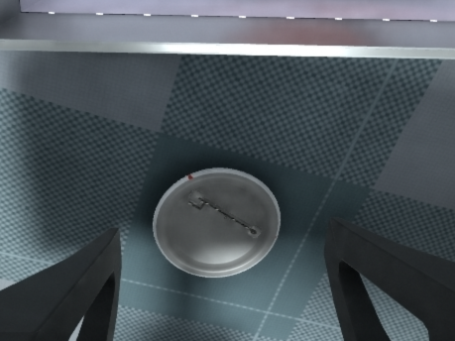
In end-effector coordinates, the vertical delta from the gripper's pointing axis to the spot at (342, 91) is 4.3 centimetres up.
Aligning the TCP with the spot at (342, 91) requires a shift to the right.
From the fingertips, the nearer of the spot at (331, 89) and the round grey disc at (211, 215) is the round grey disc at (211, 215).
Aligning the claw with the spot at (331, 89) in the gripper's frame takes 3.2 centimetres right and 4.3 centimetres up.
